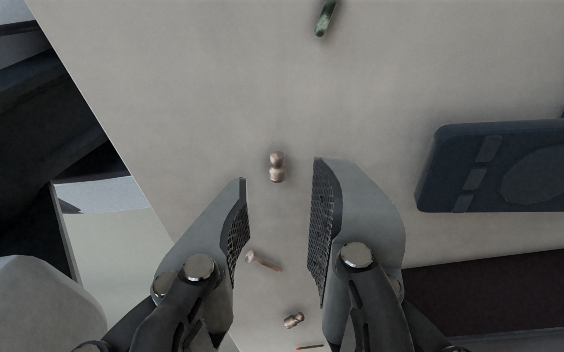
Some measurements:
**Along the line the hand is pointing, how far ahead of the fingertips does the metal screw lie? I need it in centimetres. Roughly is fine. Digits only.**
1

**Tell me the gap between the fingertips and the surface at (553, 38). I need it in centimetres. Roughly is fine. Digits only.**
11

**How far left or right should I steer the arm to line up with the metal screw? I need it in centimetres. Roughly is fine. Digits only. Count right as positive.**
-2

